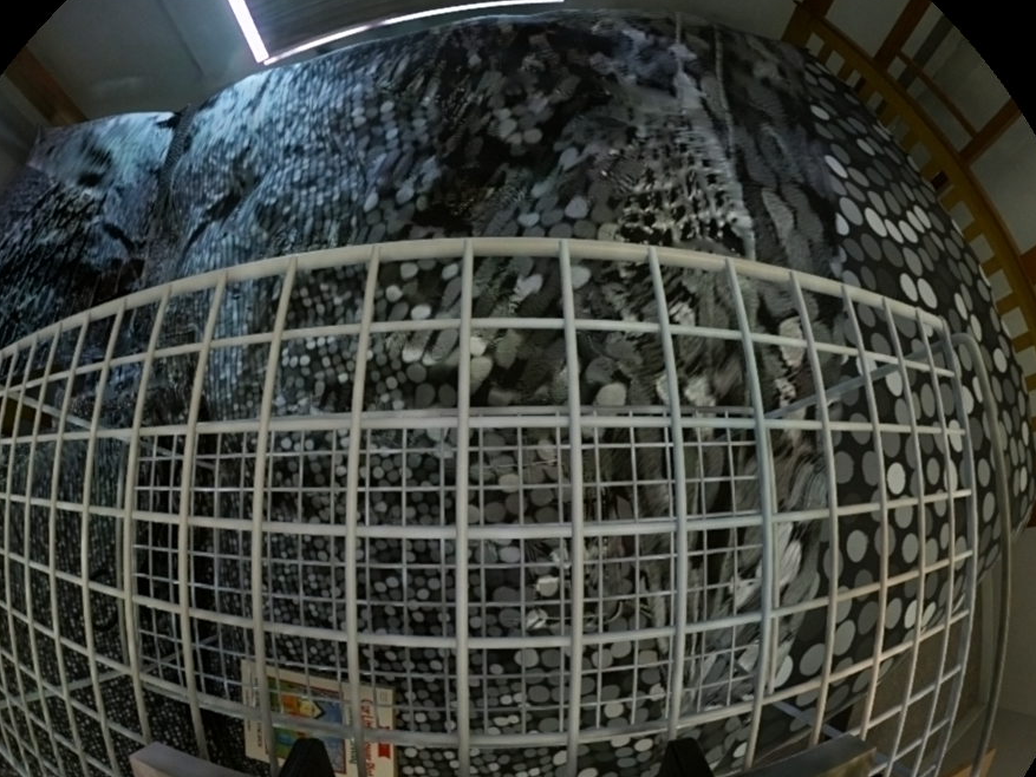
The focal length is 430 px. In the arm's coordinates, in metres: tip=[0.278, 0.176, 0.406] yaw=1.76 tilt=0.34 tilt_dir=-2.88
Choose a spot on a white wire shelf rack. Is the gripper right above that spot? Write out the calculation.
White wire shelf rack: at (655, 254)
Going straight down, the gripper lands at: (505, 581)
Error right in the image ~ 0.046 m
Error up in the image ~ 0.135 m
Image right, in the arm's axes = (cos(yaw), sin(yaw)) = (cos(1.76), sin(1.76)) = (-0.188, 0.982)
Image up, in the arm's axes = (-sin(yaw), cos(yaw)) = (-0.982, -0.188)
Move = error right * image right + error up * image up = 0.046 * (-0.188, 0.982) + 0.135 * (-0.982, -0.188) = (-0.141, 0.020) m
New position = tip + move = (0.278, 0.176) + (-0.141, 0.020) = (0.137, 0.196) m
Distance to move = sqrt((-0.141)**2 + 0.020**2) = 0.142 m
Lined up (within 0.02 m)? 0.142 >= 0.02, so no
